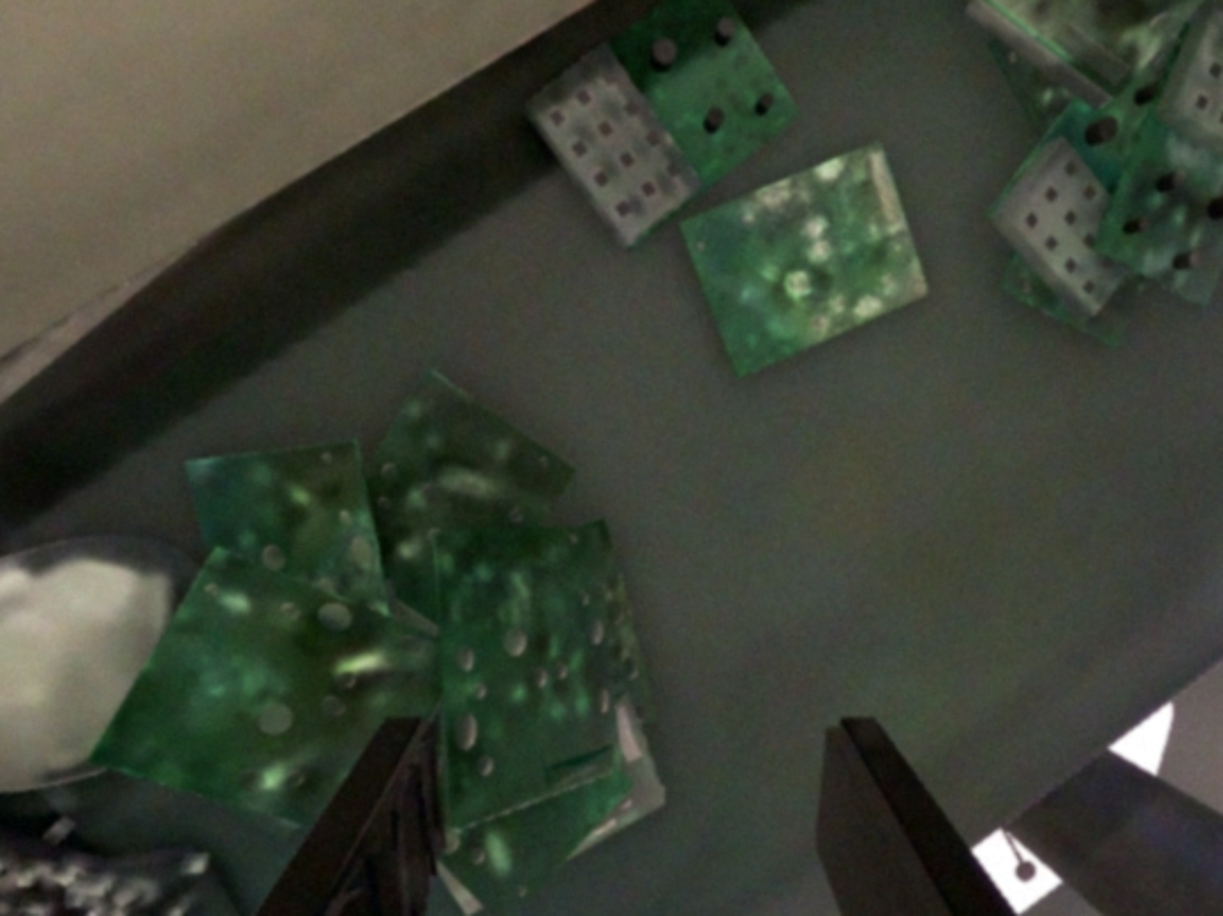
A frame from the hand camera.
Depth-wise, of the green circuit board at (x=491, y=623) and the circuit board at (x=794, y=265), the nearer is the green circuit board.
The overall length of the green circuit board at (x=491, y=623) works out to 79mm.
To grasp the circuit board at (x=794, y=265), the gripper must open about 78mm.
